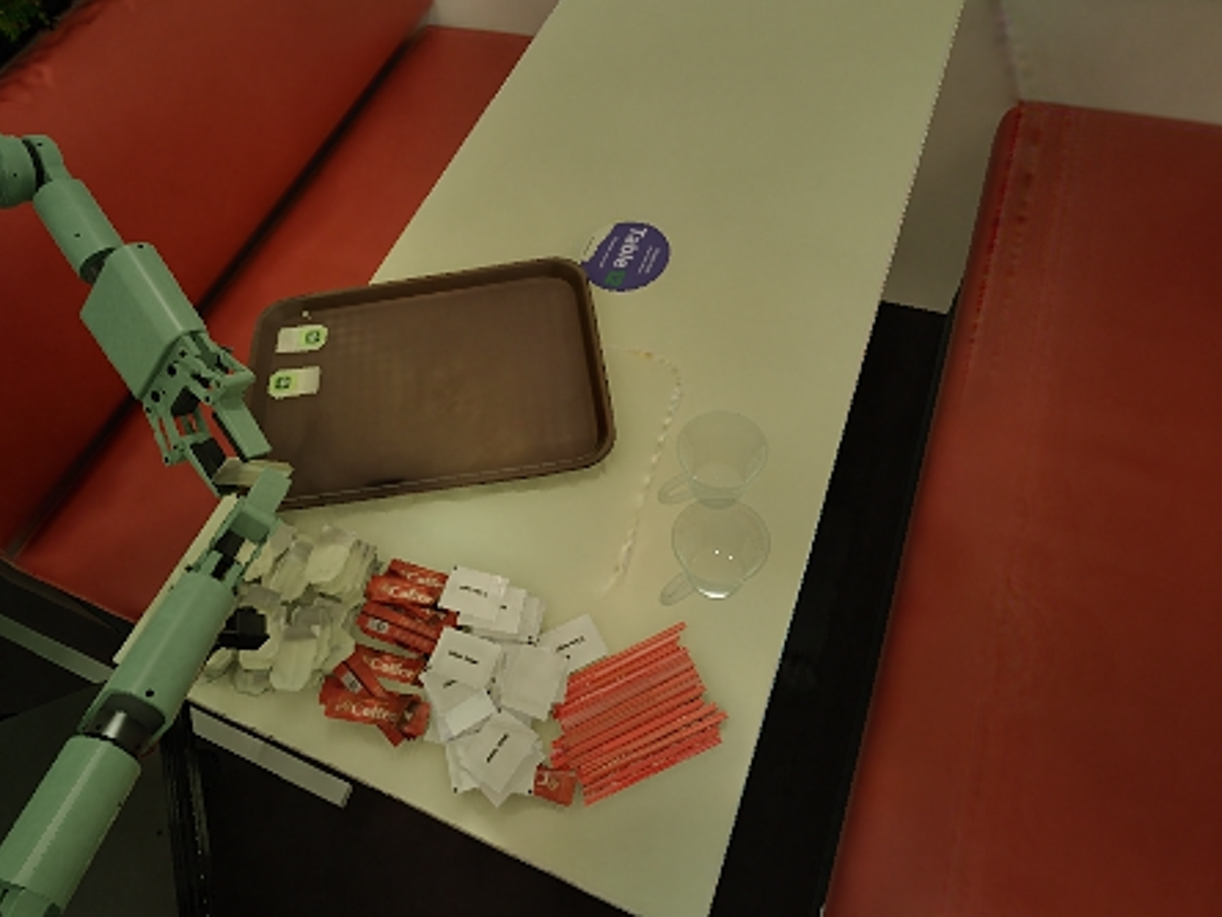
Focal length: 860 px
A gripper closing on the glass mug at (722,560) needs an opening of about eighty-three millimetres.
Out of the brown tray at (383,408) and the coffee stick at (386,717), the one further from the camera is the brown tray.
